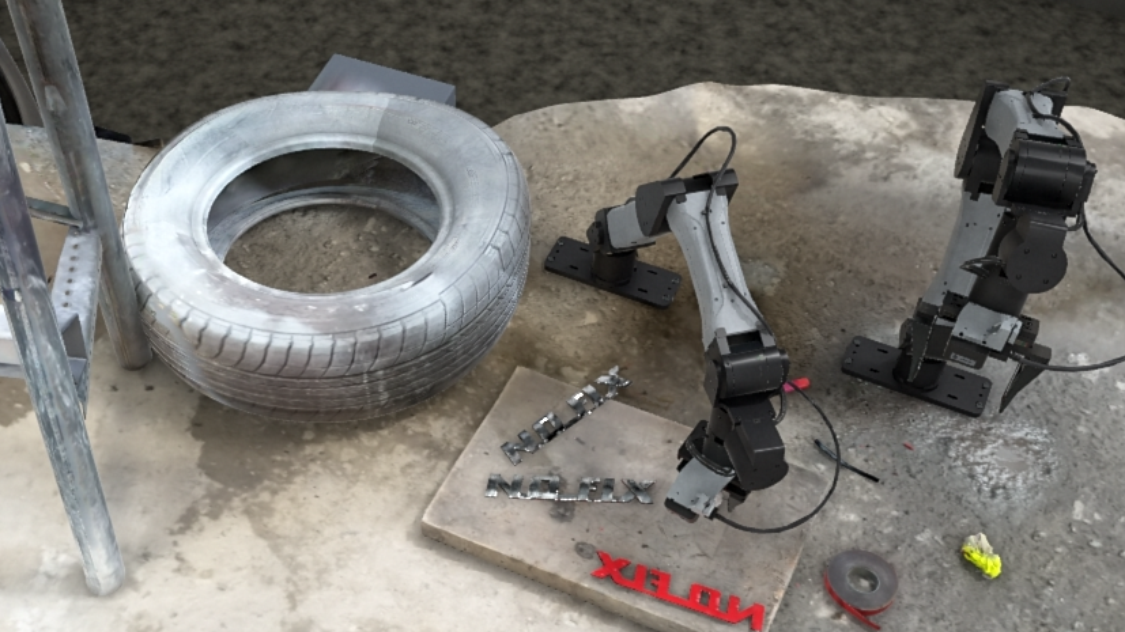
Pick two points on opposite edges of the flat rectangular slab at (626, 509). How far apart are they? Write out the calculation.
True span ≈ 45.3 cm
Opposite edges: (466, 444), (791, 576)
Span in the image = √((791 - 466)² + (576 - 444)²) = 351 px
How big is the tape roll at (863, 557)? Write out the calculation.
True span ≈ 9.0 cm
Opposite edges: (827, 567), (893, 600)
Span in the image = √((893 - 827)² + (600 - 567)²) = 74 px
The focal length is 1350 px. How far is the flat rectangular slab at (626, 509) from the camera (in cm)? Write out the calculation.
Distance from the camera = focal length · true span / span in the image = 1350 · 45.3 / 351 = 174.2 cm
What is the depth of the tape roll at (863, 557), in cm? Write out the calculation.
Distance from the camera = focal length · true span / span in the image = 1350 · 9.0 / 74 = 164.2 cm
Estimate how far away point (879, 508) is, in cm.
179.1
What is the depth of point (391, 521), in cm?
178.7
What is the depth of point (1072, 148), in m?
1.372
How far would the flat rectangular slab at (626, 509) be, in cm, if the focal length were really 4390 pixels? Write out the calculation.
Distance from the camera = focal length · true span / span in the image = 4390 · 45.3 / 351 = 566.6 cm
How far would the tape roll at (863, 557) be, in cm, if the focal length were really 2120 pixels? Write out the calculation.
Distance from the camera = focal length · true span / span in the image = 2120 · 9.0 / 74 = 257.8 cm
